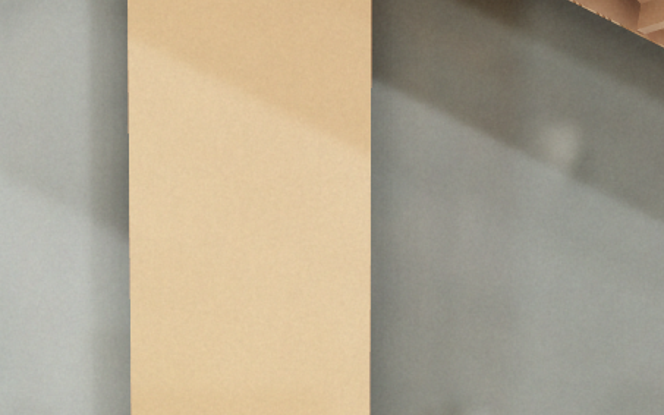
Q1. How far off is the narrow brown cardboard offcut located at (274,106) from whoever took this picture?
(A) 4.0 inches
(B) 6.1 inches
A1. A

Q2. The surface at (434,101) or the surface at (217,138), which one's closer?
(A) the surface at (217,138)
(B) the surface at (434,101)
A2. A

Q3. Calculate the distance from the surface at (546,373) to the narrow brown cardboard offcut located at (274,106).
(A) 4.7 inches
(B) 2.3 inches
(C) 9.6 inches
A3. B

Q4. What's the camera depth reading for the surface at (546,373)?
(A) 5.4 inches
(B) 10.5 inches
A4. A

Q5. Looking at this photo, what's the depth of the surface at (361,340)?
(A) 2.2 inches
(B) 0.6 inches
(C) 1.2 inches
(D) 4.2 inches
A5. D

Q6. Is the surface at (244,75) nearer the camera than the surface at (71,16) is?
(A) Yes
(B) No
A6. A

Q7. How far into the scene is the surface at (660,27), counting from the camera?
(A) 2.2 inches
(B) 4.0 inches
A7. B

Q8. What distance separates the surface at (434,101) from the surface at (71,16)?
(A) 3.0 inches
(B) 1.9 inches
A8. B

